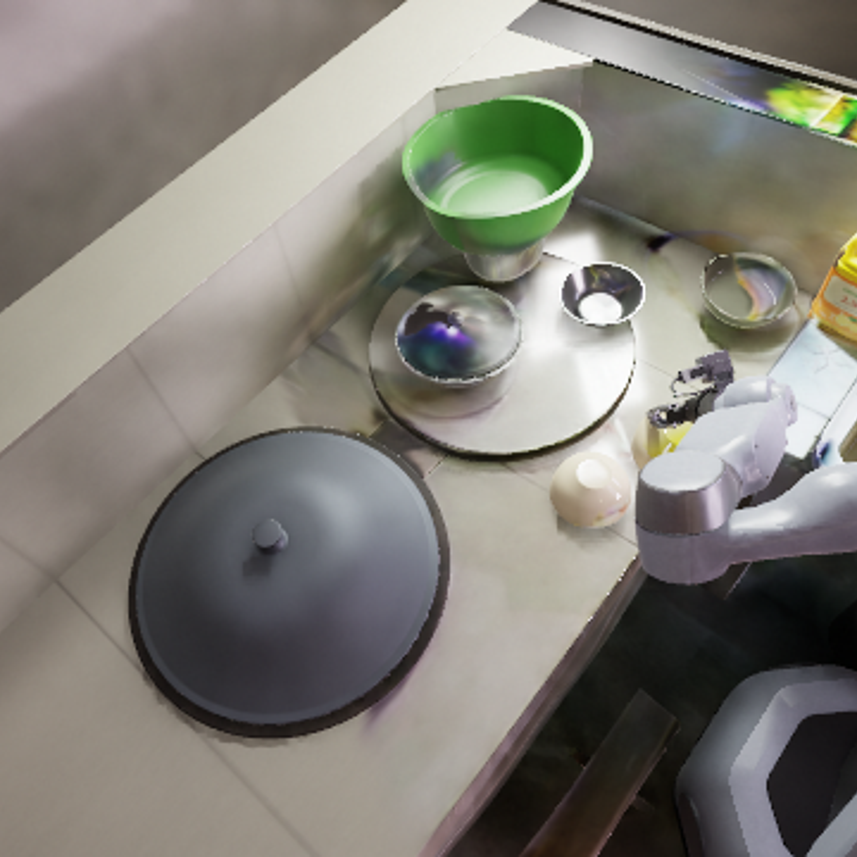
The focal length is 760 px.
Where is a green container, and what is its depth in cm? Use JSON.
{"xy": [517, 155], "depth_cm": 158.4}
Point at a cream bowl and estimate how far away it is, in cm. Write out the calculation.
Location: (605, 489)
Edge pixels: (550, 490), (630, 490)
Apparent size = 630 - 550 = 80 px
Real size ≈ 13.3 cm
Depth = focal length × real size / apparent size = 760 × 13.3 / 80 = 126.3 cm
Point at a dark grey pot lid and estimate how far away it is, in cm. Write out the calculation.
Location: (232, 615)
Edge pixels: (176, 688), (398, 466)
Apparent size = √((398 - 176)² + (688 - 466)²) = 314 px
Real size ≈ 52.9 cm
Depth = focal length × real size / apparent size = 760 × 52.9 / 314 = 128.0 cm
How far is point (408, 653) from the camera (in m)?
1.215
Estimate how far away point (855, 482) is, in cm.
73.4
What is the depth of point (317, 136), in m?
1.444
